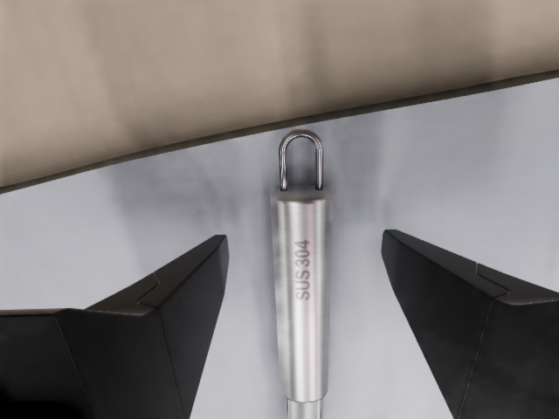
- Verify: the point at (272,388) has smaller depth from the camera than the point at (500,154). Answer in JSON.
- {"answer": false}
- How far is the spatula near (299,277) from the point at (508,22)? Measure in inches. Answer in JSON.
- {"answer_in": 4.6}
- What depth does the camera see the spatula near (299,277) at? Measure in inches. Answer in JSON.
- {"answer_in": 4.5}
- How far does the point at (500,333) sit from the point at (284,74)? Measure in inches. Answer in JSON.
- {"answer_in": 4.1}
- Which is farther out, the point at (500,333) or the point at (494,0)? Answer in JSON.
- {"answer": "point at (494,0)"}
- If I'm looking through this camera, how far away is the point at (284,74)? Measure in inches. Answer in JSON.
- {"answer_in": 4.6}
